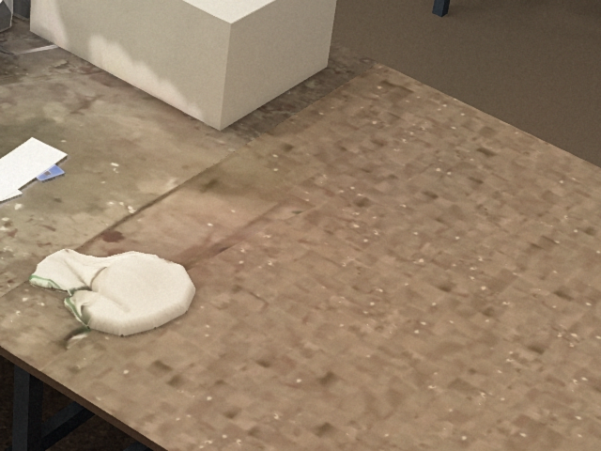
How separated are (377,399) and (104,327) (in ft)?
1.530

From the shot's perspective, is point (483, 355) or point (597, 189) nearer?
point (483, 355)

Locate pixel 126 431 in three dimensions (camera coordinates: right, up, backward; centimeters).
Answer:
(-27.3, -32.3, -276.3)

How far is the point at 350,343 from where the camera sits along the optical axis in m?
2.980

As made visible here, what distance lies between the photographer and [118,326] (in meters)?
2.919

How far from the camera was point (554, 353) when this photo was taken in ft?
9.914

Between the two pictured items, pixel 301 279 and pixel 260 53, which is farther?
pixel 260 53

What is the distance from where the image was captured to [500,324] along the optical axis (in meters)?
3.070

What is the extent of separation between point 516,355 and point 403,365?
0.674ft

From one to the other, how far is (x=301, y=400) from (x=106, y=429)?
100.9 cm

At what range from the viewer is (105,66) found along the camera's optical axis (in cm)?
358.4

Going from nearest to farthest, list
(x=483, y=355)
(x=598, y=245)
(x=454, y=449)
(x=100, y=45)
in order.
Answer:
(x=454, y=449), (x=483, y=355), (x=598, y=245), (x=100, y=45)

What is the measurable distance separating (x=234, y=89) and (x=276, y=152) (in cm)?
14.8

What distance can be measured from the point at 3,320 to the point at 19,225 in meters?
0.271

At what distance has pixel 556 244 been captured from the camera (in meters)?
3.284

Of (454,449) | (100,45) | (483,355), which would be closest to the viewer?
(454,449)

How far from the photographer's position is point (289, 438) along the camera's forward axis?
9.098ft

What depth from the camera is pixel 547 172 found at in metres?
3.480

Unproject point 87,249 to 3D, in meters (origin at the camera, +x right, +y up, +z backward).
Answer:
(-0.375, -0.042, -3.107)

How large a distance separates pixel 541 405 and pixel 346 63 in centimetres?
108.4

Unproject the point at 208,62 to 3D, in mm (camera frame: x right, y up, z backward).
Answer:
(-176, 314, -3398)

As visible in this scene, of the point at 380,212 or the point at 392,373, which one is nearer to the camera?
the point at 392,373

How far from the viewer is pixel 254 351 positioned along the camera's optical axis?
9.622ft
